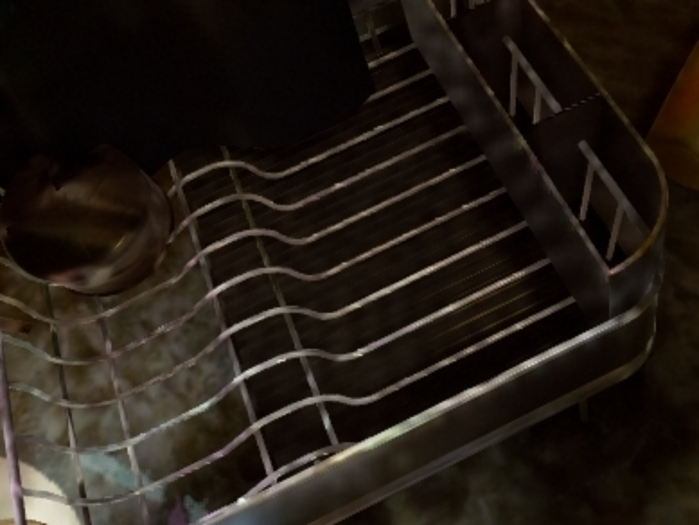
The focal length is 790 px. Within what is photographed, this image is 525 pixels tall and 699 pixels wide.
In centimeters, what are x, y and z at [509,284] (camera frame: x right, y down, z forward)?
(10.1, 1.4, 48.9)

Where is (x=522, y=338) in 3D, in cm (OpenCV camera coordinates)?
(10.4, 4.6, 46.8)

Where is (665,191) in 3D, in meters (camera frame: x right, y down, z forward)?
(0.141, -0.032, 0.340)

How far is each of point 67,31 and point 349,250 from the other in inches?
8.19

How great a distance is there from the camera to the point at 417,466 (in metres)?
0.399

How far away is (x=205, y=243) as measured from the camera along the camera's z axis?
1.879 feet

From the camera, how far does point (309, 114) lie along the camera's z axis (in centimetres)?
50.2

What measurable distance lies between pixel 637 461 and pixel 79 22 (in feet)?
1.289

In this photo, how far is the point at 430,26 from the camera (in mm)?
469

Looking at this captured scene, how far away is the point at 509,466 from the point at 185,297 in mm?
261

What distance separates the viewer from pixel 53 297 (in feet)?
2.019

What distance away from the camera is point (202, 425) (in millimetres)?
526

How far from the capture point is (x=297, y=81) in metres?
0.481

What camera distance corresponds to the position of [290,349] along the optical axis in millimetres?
511

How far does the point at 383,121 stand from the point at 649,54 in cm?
20.6

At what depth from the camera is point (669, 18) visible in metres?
0.588
